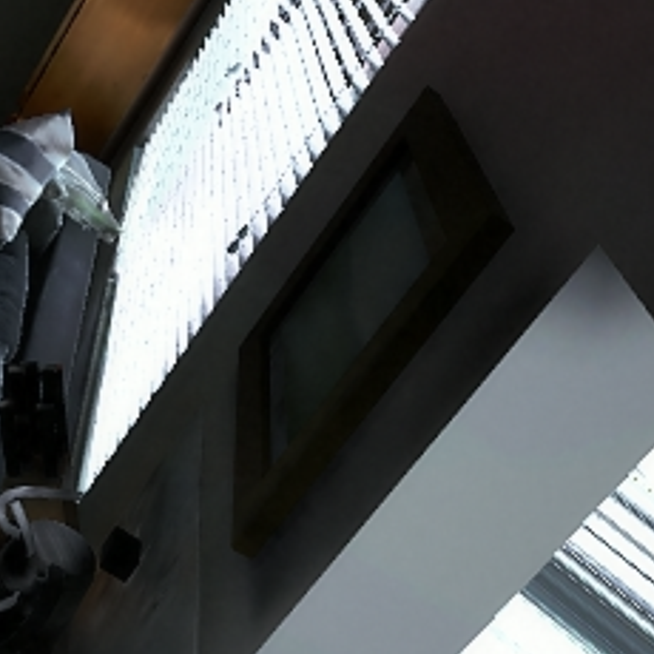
Work out how far point [41, 530] is from the camera's viewpoint. (Unit: m)
Answer: 1.6 m or so.
Compute the depth of point [245, 462] in camera coordinates. (Unit: m)
Answer: Looks like 1.4 m.
What's the z-distance of point [63, 479] from the camera in m?
Answer: I'd say 1.7 m.
